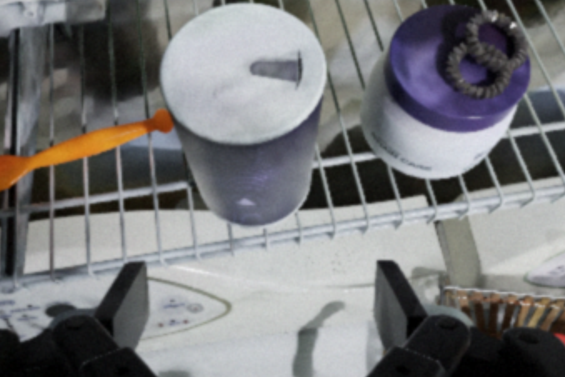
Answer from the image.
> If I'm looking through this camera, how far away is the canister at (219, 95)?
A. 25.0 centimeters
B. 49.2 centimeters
A. 25.0 centimeters
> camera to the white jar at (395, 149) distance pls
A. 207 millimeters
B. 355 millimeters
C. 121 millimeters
B. 355 millimeters
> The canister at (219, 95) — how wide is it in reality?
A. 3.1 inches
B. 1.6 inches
A. 3.1 inches
